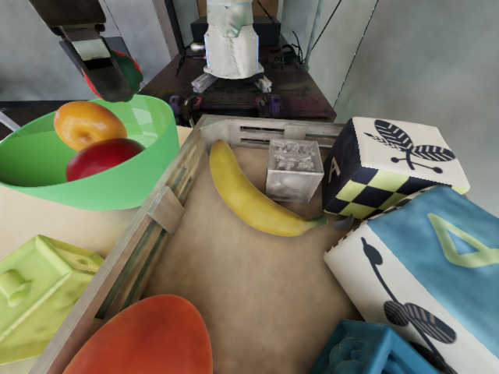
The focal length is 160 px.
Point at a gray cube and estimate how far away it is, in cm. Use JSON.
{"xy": [284, 164], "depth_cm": 15.9}
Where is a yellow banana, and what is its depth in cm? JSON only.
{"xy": [245, 196], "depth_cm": 15.7}
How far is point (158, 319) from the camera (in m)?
0.083
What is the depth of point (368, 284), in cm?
10.3
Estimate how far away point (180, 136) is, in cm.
29.0
